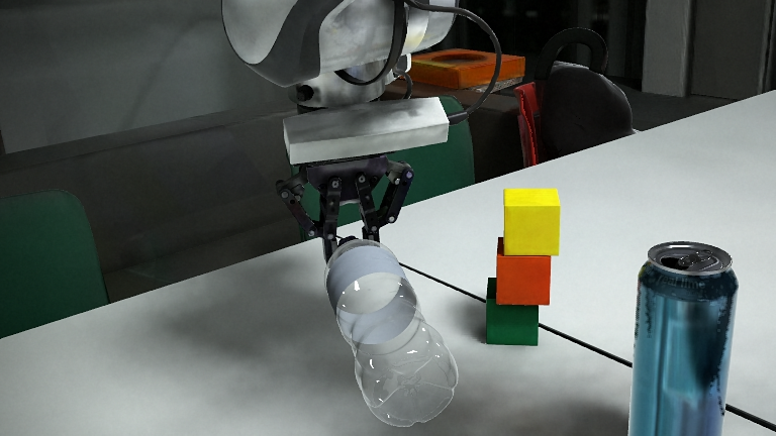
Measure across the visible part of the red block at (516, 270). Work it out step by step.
True size ≈ 4.9 cm
Opposite edges: (496, 270), (550, 272)
Size in the image = √((550 - 496)² + (272 - 270)²) = 54 px
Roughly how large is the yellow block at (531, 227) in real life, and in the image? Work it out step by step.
True size ≈ 6.5 cm
Opposite edges: (531, 188), (531, 255)
Size in the image = 255 - 188 = 67 px
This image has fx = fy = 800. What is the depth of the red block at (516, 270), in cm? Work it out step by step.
Depth = focal length · true size / size in the image = 800 · 4.9 / 54 = 72.6 cm
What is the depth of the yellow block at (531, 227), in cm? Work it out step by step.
Depth = focal length · true size / size in the image = 800 · 6.5 / 67 = 77.6 cm
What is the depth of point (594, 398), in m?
0.687
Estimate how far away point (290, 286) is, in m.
0.936
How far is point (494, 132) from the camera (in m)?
2.148
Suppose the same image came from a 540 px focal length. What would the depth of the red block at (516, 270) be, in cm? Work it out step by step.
Depth = focal length · true size / size in the image = 540 · 4.9 / 54 = 49.0 cm
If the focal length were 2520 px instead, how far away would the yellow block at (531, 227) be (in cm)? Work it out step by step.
Depth = focal length · true size / size in the image = 2520 · 6.5 / 67 = 244.5 cm
